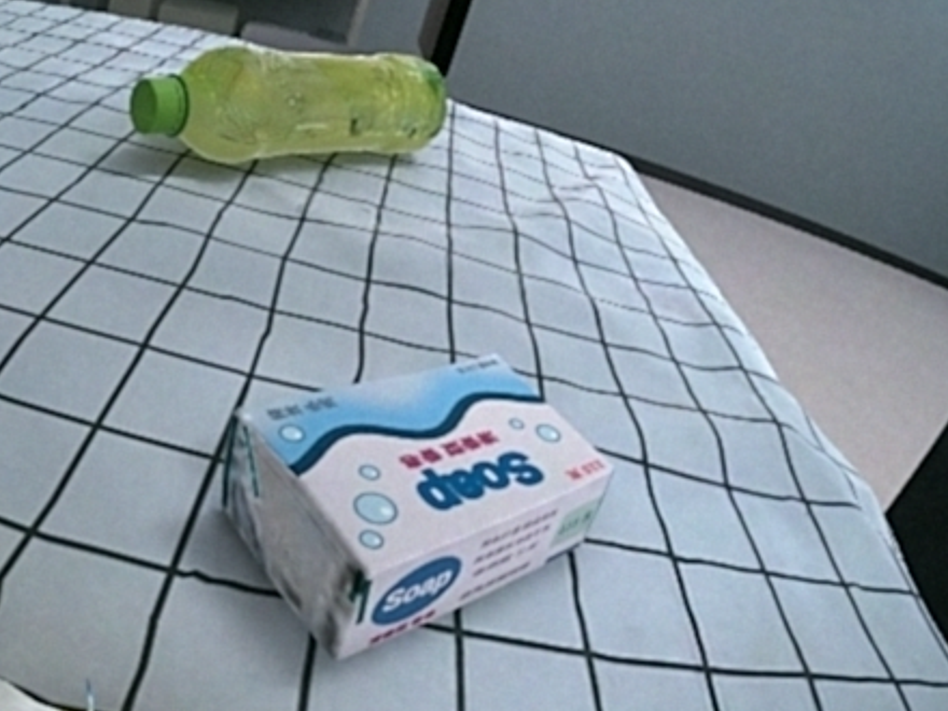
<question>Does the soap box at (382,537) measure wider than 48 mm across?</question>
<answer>yep</answer>
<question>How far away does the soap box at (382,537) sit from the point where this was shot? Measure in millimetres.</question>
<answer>The soap box at (382,537) lies at roughly 180 mm from the camera.</answer>
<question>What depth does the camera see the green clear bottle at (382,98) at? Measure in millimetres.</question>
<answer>By my estimate, the green clear bottle at (382,98) is 466 mm from the camera.</answer>
